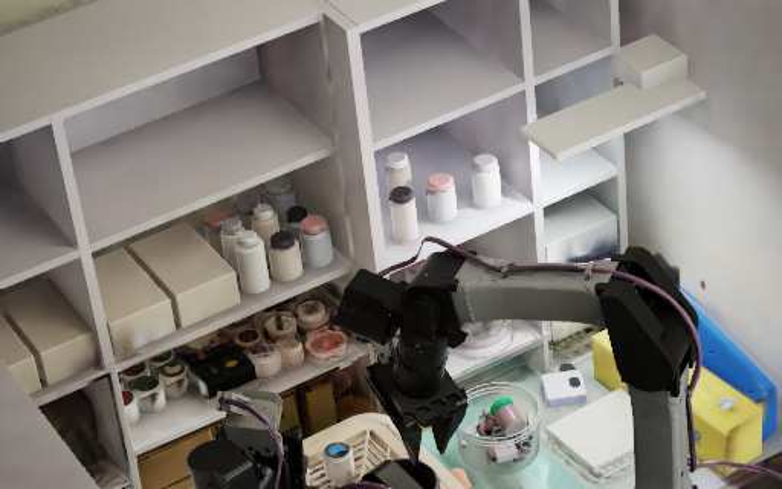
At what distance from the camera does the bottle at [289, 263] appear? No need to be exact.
Looks like 9 feet.
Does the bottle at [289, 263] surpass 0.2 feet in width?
no
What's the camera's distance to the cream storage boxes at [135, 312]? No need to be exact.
8 feet, roughly.
